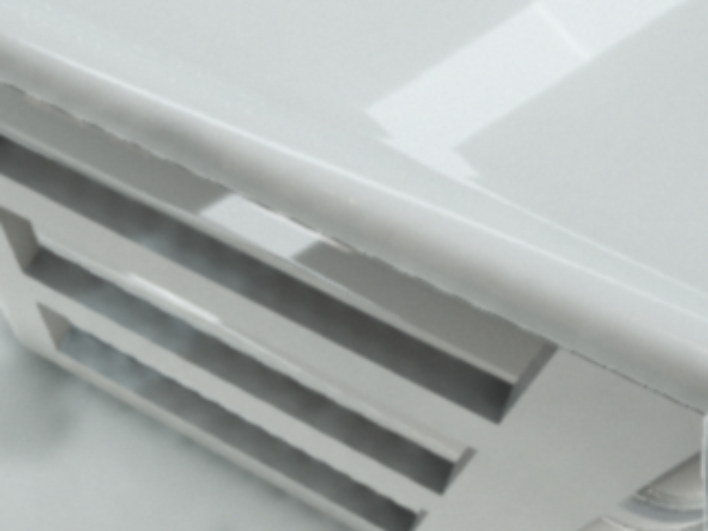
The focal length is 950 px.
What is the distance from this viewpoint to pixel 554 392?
0.139m

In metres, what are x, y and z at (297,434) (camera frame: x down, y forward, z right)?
(0.036, 0.213, -0.014)

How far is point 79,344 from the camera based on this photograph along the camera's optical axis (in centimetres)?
25.6

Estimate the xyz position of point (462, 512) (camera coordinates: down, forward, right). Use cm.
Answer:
(4.8, 20.4, 2.0)

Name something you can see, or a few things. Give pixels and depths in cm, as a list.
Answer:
- small drawer cabinet [693,53]: 14.3 cm

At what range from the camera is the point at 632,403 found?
0.430 feet

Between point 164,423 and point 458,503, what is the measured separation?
97mm

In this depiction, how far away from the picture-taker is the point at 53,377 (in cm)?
26.6

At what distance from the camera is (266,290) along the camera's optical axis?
16.2 centimetres

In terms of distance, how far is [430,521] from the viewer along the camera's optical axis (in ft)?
0.723

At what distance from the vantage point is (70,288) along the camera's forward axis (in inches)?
8.29

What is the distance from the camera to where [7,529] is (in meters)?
0.249
